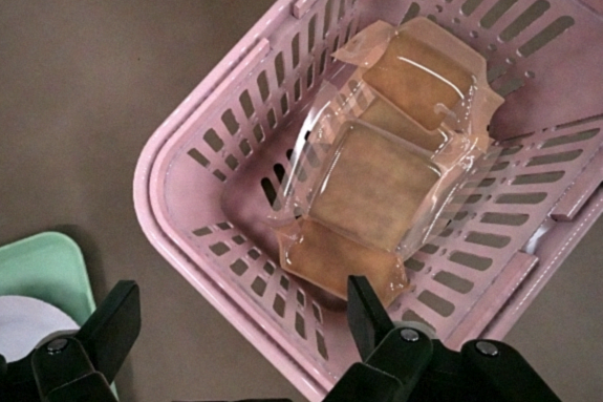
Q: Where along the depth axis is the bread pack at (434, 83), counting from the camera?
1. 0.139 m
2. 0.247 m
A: 2.
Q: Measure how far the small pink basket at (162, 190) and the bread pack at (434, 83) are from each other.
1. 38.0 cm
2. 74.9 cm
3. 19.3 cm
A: 3.
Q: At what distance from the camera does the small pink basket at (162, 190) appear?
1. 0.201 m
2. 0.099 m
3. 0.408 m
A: 1.
